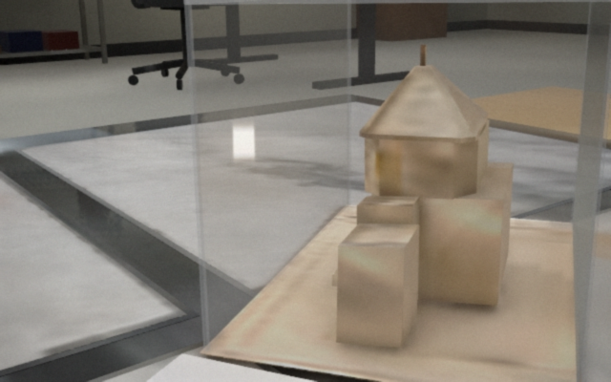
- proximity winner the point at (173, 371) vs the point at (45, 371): The point at (173, 371)
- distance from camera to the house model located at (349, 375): 359mm
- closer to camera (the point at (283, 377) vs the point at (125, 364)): The point at (283, 377)
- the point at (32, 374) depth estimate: 372mm
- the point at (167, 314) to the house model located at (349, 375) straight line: 130mm
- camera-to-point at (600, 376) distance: 362mm
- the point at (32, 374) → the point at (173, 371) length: 93mm
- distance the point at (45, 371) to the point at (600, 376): 277mm
